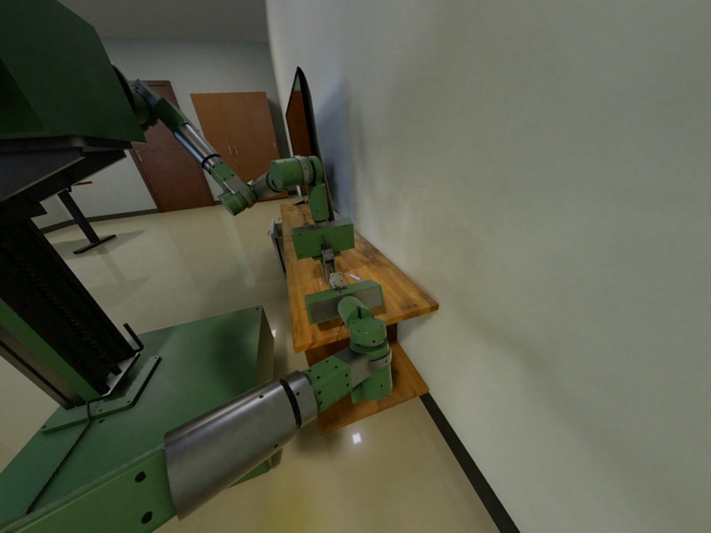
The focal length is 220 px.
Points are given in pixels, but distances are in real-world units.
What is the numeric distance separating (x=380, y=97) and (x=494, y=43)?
362 mm

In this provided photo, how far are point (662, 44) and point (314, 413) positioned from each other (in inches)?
16.79

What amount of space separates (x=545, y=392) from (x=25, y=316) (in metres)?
0.941

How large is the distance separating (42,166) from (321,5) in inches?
42.58

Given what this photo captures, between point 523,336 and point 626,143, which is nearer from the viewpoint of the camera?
point 626,143

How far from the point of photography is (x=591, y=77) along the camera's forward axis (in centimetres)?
20.8

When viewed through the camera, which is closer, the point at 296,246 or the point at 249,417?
the point at 249,417

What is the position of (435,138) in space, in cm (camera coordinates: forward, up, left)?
(42.4, 24.8, -15.5)

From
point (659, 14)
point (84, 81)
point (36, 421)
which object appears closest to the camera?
point (659, 14)

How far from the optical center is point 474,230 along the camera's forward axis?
381mm

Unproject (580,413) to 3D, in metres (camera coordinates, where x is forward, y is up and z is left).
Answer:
(0.281, -0.189, -0.289)

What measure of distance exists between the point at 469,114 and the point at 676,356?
0.367m

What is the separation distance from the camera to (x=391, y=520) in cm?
52.6

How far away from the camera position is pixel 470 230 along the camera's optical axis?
391 millimetres

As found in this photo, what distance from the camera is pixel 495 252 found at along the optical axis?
35.1 cm

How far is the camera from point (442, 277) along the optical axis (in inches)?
19.63

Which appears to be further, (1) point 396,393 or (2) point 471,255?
(1) point 396,393

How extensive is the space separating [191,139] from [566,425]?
3.392 ft

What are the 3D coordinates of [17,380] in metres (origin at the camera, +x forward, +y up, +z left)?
(0.992, -0.517, 1.531)

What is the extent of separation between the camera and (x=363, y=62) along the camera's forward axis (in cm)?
64.0

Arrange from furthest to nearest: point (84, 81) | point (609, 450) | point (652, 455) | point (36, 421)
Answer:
point (36, 421) → point (84, 81) → point (609, 450) → point (652, 455)

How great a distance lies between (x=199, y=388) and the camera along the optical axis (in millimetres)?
607

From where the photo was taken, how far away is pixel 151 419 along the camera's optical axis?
1.778 feet
